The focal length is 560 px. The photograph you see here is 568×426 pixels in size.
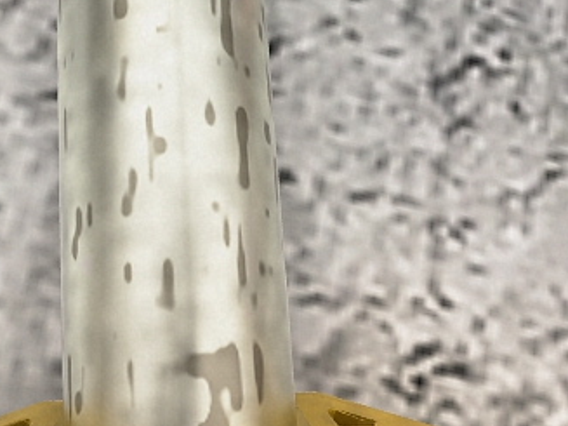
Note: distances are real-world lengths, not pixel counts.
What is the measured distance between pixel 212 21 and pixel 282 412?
0.174 feet

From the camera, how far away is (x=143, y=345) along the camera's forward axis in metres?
0.066

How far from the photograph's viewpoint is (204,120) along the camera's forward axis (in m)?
0.074

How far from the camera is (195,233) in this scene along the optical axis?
70mm

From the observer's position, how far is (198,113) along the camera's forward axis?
74 millimetres

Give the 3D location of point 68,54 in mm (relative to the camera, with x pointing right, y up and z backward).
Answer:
(-31, 23, -79)

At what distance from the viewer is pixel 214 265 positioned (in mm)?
70

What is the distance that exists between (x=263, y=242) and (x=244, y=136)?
1.5 cm

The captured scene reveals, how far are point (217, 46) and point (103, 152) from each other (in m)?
0.021

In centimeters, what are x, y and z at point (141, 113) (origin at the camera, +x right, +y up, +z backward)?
(-1.9, 1.3, -7.2)

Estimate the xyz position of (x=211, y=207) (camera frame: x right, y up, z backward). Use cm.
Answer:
(-1.0, 0.1, -7.2)

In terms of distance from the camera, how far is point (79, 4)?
0.079 m

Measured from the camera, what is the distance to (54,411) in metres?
0.077

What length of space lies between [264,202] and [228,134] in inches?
0.42

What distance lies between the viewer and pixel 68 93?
0.078m

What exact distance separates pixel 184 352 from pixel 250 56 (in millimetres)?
43

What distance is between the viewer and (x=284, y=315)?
79mm

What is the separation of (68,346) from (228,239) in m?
0.026
